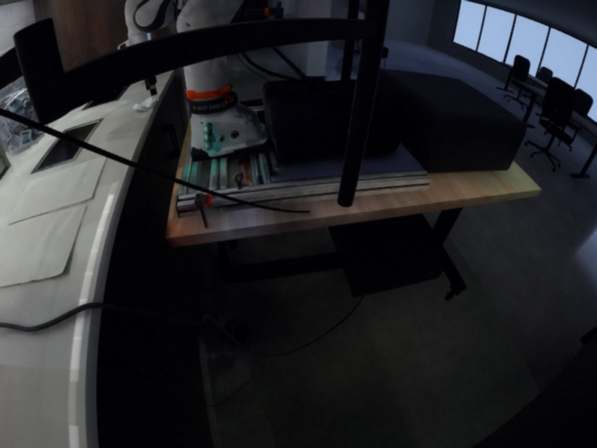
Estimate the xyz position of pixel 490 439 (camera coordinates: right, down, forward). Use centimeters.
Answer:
(74.2, 83.2, 66.3)

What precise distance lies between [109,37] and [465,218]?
8.038ft

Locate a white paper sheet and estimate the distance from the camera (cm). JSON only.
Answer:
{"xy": [40, 250], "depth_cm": 37.5}

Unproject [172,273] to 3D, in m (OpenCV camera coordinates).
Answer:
(-0.427, 0.168, 0.876)

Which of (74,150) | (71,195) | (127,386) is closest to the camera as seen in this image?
(127,386)

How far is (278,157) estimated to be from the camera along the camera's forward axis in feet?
2.262

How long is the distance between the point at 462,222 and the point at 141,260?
6.256ft

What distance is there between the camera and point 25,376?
0.724ft

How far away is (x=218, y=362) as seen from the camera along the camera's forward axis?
1.061 meters

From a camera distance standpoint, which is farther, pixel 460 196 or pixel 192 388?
pixel 192 388

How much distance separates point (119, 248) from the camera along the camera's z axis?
0.486 m

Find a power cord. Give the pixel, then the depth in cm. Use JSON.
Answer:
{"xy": [31, 328], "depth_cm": 26.4}

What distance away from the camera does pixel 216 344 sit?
1.120m

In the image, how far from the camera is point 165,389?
540 millimetres

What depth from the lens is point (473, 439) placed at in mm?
788

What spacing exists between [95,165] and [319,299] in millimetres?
1089

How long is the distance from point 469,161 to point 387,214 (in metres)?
0.356

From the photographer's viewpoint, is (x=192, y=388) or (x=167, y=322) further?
(x=192, y=388)

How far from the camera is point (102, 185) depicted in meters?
0.514
